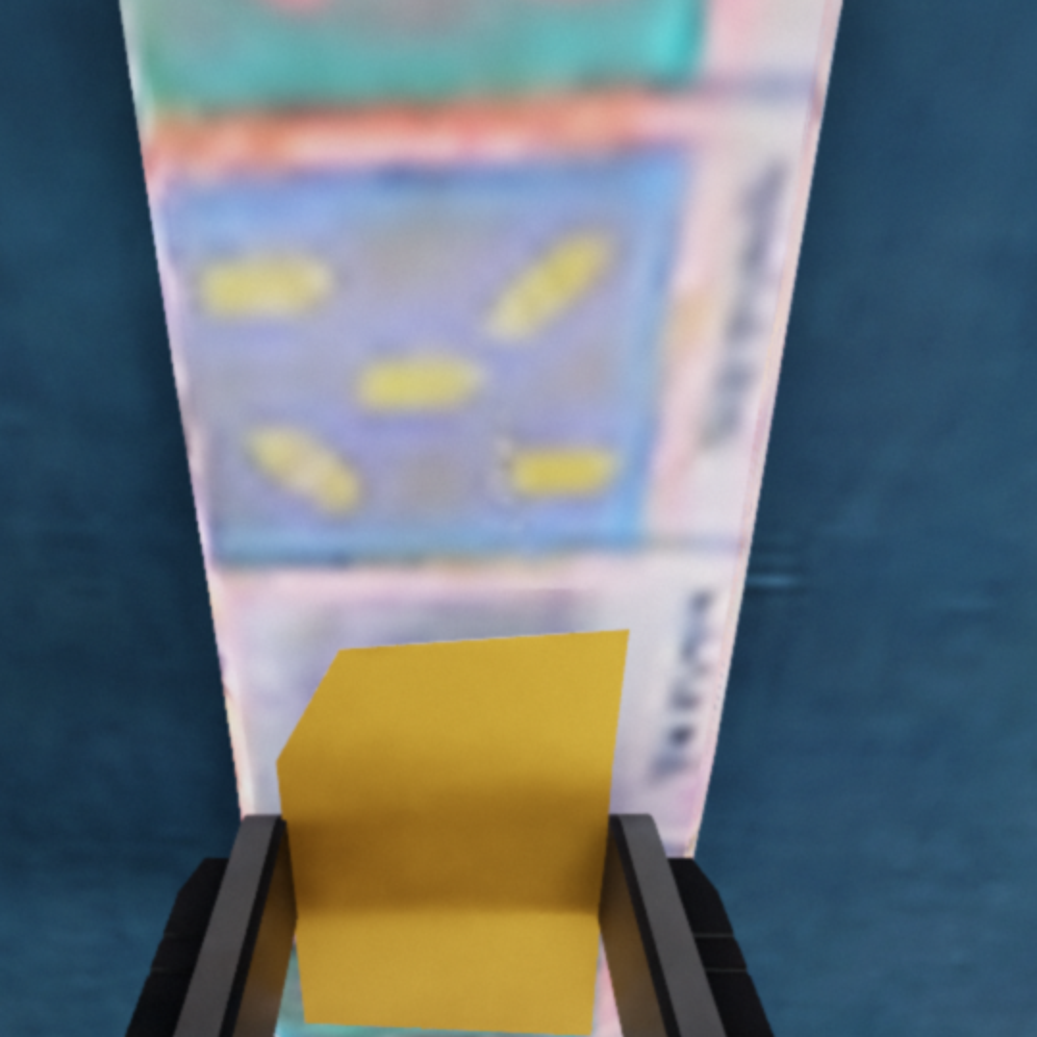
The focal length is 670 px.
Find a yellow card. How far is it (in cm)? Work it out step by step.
Position in the image: (435, 895)
Opposite edges: (283, 818), (607, 832)
Apparent size = sqrt((607 - 283)**2 + (832 - 818)**2) = 324 px
Physical size ~ 4.9 cm
Distance = focal length * physical size / apparent size = 670 * 4.9 / 324 = 10.1 cm
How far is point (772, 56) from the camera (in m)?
0.071
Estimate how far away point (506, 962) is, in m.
0.111
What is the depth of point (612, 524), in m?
0.091
